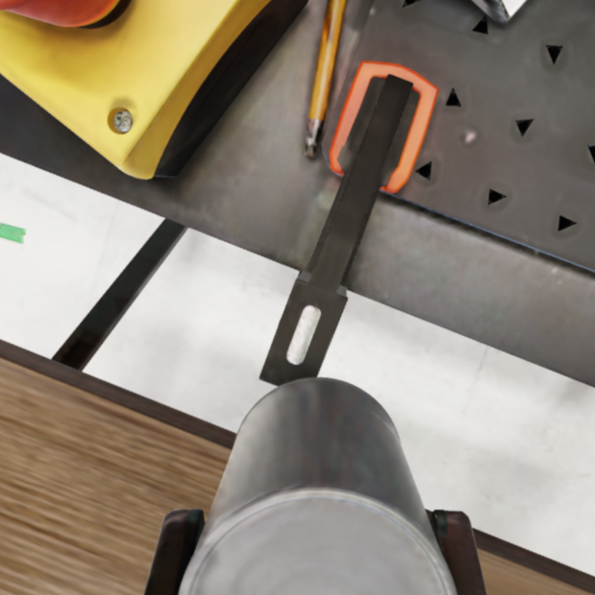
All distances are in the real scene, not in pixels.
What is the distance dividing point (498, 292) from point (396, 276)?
0.037m

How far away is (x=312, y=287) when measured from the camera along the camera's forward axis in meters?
0.179

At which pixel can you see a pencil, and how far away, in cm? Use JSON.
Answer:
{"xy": [328, 44], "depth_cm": 20.3}

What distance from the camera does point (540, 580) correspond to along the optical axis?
9.35 inches

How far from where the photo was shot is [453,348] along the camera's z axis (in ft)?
3.065

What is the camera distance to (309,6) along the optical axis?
0.209m

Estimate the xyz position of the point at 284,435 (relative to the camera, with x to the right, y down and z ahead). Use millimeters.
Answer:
(-2, 26, 117)

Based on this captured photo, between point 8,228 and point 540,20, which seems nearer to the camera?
point 540,20

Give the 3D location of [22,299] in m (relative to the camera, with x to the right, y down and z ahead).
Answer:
(-0.432, 0.001, 0.988)

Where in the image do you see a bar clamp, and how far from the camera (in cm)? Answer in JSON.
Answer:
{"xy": [384, 117], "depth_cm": 18.2}

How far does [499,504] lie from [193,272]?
602mm

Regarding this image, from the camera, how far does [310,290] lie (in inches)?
7.05

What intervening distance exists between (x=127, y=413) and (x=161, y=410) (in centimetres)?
1.4

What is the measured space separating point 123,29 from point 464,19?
4.28 inches

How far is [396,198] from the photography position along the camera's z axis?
0.216 m

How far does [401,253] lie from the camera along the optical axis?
0.717ft

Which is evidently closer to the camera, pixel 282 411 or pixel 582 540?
pixel 282 411

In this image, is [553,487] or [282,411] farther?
[553,487]

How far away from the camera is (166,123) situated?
17.6 centimetres
